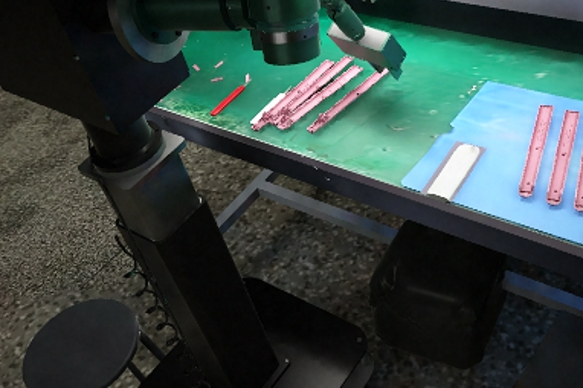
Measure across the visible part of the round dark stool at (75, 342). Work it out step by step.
Physical size ≈ 31.6 cm
Edges: (30, 342), (154, 342)
Size in the image = 154 - 30 = 124 px
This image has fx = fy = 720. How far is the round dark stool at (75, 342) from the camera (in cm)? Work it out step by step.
Distance from the camera = focal length × physical size / size in the image = 720 × 31.6 / 124 = 183.5 cm
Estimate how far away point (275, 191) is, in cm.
258.1
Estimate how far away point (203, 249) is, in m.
1.447
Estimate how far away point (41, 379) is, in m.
1.771
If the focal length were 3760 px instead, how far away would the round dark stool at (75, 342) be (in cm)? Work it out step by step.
Distance from the camera = focal length × physical size / size in the image = 3760 × 31.6 / 124 = 958.2 cm
